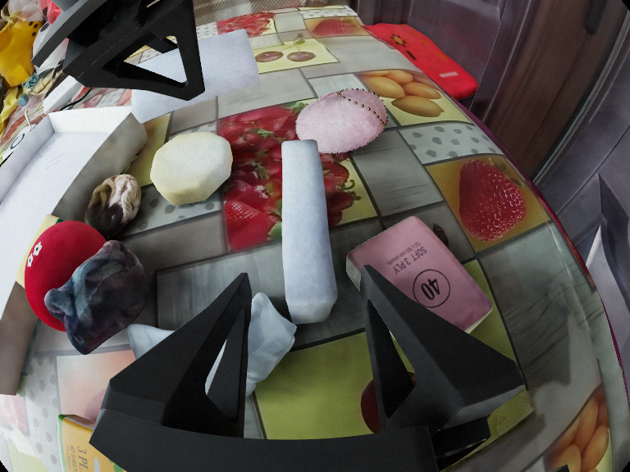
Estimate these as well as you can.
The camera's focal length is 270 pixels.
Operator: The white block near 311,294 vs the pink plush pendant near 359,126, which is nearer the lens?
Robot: The white block, it seems.
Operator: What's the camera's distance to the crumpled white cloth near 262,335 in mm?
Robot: It's roughly 106 millimetres from the lens.
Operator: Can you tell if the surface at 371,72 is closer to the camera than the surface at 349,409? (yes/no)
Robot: no
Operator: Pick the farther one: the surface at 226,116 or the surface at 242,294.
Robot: I think the surface at 226,116.
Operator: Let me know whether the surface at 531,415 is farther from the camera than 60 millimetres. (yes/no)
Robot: yes
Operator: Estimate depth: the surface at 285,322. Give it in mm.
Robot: Its depth is about 136 millimetres.
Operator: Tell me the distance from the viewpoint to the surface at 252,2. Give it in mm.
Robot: Looks like 463 millimetres.
